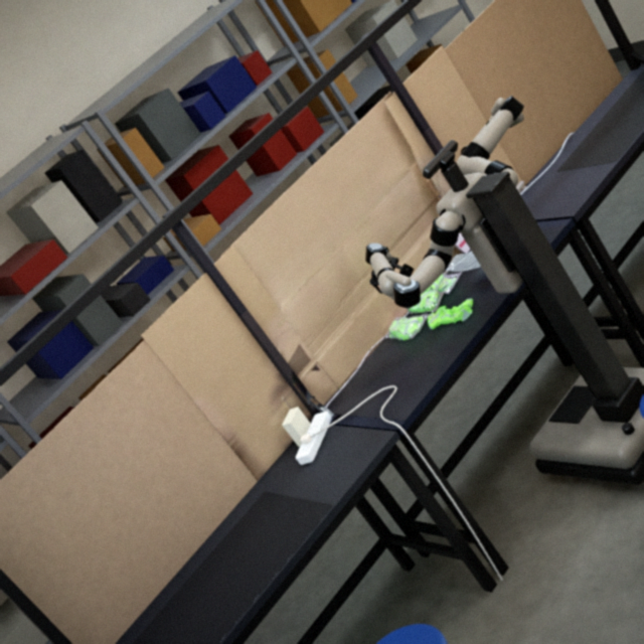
Depth to the brown cardboard sheet near <199, 327>, please. [m]
Answer: 3.87 m
how far away is the filled bag near <413, 323> from the camera in this shot
[m]
Answer: 4.20 m
I want to know how far the power strip near <307, 447> is from the camera. [m]
Answer: 3.91 m
Find the distance between pixel <627, 132> and the camera. [m]
Answer: 4.58 m
Are the camera and pixel <314, 298> separated by more than 2.6 m?
Answer: yes
Is pixel <354, 194> more remote from the camera than pixel <32, 613>?
Answer: yes
Between the power strip near <307, 447> and the filled bag near <413, 323>, what's the distance, in m?
Answer: 0.66 m
Camera-wise, pixel <442, 567> or pixel <580, 20>, which is closer?
Answer: pixel <442, 567>
